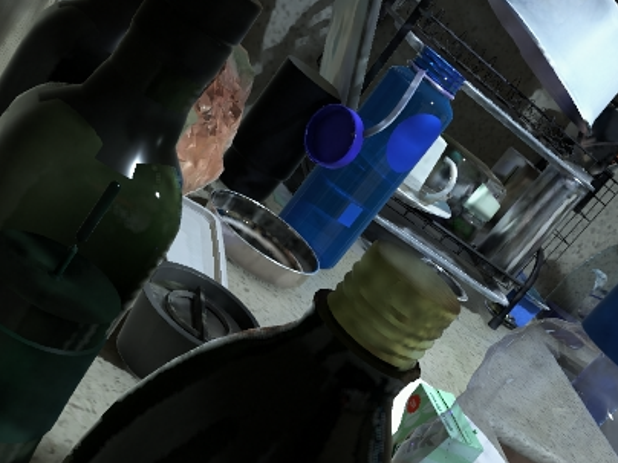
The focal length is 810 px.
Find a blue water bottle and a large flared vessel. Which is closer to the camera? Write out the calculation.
Blue water bottle: at (374, 168), depth ~ 91.7 cm
Large flared vessel: at (589, 28), depth ~ 112.4 cm
Depths: 91.7 < 112.4
Closer to the camera: blue water bottle
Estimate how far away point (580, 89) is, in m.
1.152
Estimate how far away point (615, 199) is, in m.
1.557
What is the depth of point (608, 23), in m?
1.127
